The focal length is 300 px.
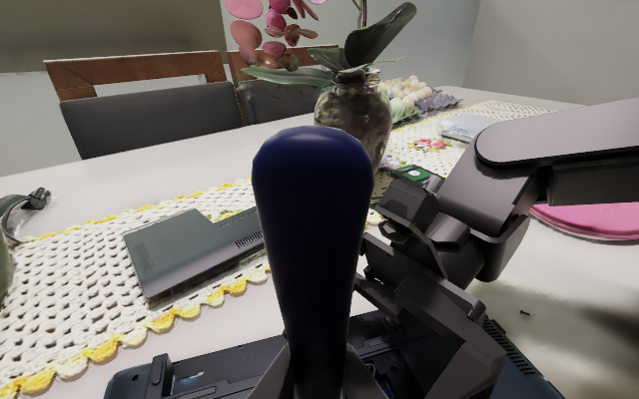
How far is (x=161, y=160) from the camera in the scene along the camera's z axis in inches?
28.68

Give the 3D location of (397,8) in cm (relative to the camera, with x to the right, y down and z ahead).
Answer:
(10.7, -26.1, 41.3)

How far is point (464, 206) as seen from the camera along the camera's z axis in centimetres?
24.7

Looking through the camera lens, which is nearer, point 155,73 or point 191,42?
point 155,73

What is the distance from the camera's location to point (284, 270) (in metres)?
0.072

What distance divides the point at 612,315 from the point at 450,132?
1.886 feet

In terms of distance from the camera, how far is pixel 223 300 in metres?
0.353

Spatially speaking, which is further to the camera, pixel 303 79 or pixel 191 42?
pixel 191 42

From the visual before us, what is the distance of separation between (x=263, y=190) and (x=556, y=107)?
1457 millimetres

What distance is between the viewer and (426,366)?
0.252 metres

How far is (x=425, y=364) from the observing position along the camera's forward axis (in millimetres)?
253

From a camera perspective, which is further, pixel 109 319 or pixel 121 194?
pixel 121 194

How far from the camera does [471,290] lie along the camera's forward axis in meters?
0.365

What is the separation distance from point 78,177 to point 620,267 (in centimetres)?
95.9

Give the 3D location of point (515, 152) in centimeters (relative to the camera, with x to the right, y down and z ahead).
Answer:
(15.2, -3.7, 23.4)

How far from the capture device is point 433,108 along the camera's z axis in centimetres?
104.6

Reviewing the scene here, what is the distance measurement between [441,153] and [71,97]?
0.958 metres
